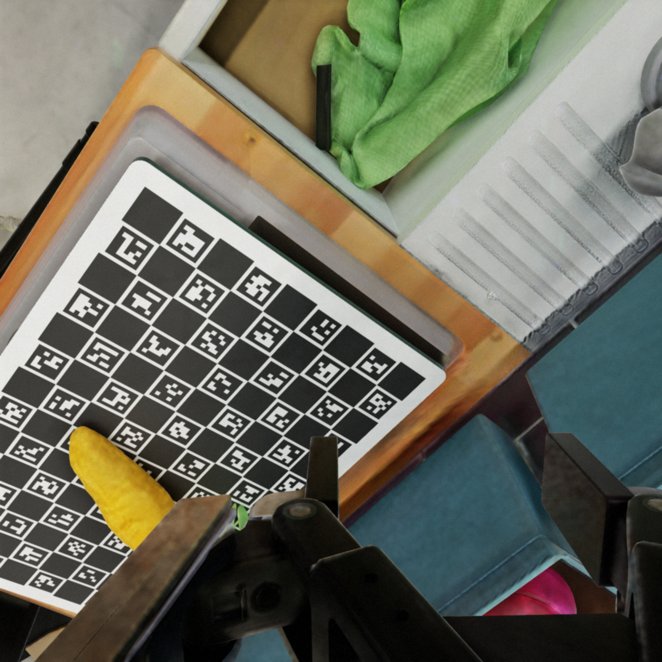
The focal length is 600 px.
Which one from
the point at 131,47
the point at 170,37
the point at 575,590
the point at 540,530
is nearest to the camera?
the point at 540,530

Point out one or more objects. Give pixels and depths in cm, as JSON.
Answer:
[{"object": "yellow carrot toy", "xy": [133, 513], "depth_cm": 33.2}]

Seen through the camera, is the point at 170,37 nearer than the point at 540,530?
No

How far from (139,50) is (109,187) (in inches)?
23.35

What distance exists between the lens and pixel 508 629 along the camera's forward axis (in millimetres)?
90

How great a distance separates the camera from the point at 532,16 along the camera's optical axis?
1.049 feet

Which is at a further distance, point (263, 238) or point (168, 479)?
point (168, 479)

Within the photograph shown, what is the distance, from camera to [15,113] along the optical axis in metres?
0.81

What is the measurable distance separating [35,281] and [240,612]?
26.0 cm

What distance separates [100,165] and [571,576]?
1.066 ft

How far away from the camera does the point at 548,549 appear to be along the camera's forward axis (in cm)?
24.1

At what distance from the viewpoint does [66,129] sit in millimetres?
831

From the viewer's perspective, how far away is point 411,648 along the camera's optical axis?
7.6 centimetres

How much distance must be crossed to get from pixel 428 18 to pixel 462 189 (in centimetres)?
10.8

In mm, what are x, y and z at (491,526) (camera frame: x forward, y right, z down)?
(278, 74, 91)

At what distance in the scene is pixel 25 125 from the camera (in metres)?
0.82

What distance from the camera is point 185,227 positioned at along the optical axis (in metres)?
0.28

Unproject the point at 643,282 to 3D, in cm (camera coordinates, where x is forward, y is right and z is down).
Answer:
(29.7, 15.5, -2.4)
